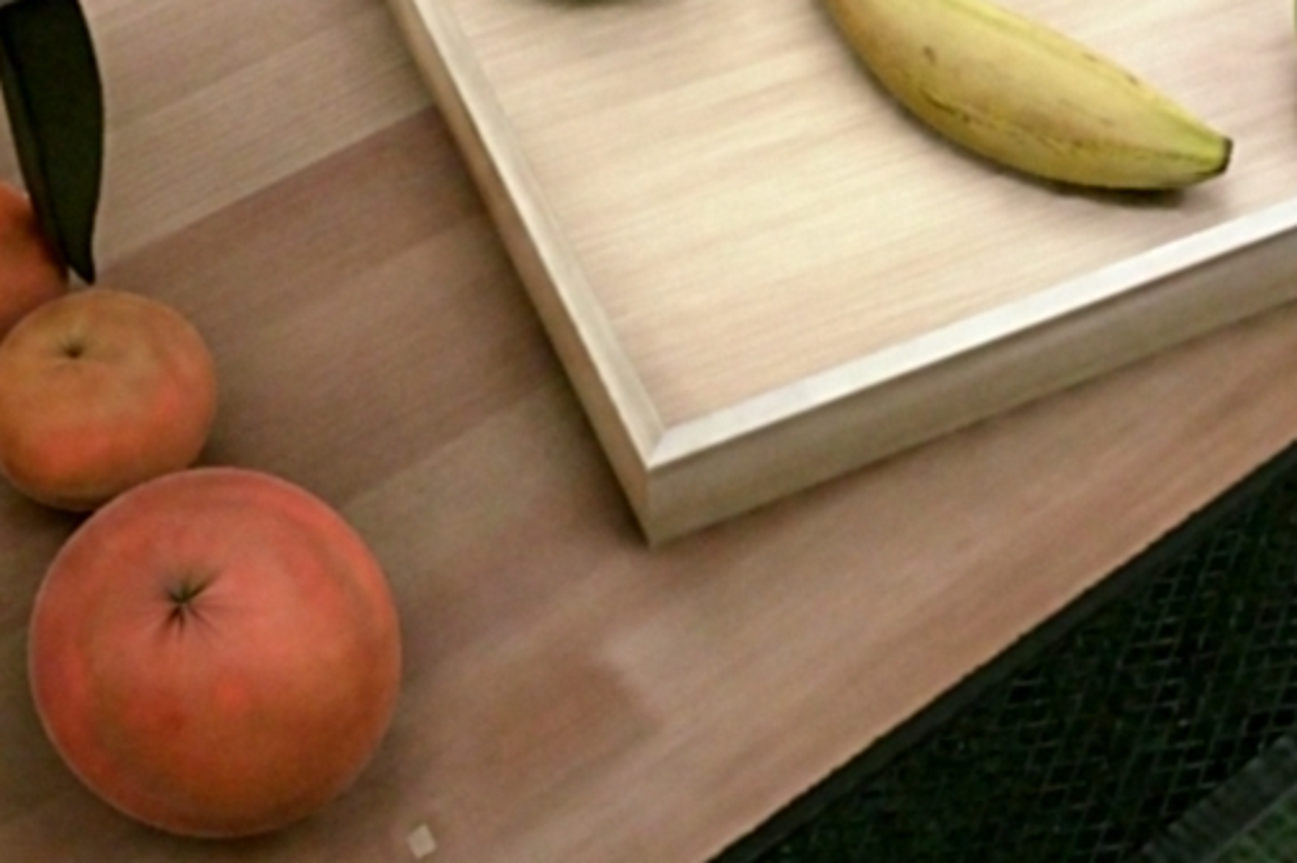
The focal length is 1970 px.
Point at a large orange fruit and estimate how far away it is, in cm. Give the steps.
Pixel: (147, 684)
Endpoints: (28, 652), (400, 652)
Size in pixels = 400 - 28 = 372 px
True size ~ 7.4 cm
Depth = focal length * true size / size in pixels = 1970 * 7.4 / 372 = 39.2 cm
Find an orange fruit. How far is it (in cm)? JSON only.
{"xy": [68, 373], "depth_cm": 45.9}
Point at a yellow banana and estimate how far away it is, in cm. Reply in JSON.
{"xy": [1072, 91], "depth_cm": 53.5}
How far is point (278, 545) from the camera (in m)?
0.404
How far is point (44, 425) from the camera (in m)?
0.456
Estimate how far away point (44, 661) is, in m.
0.398
